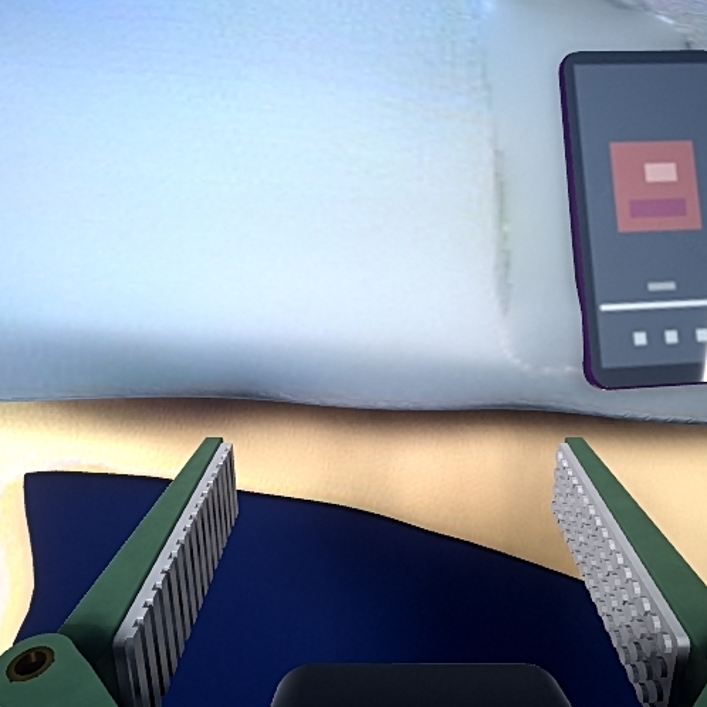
[request] In this picture, how far from the camera is the phone at 640,313? A rough figure will do.
[reply] It's about 0.24 metres away.
[request] What's the camera's distance to the spot at pixel 528,151? A rough figure will do.
[reply] I'd estimate 0.25 metres.
[request] Report the depth difference of the spot at pixel 74,308 with respect to the spot at pixel 213,547. A rough figure will do.
[reply] by 0.11 metres
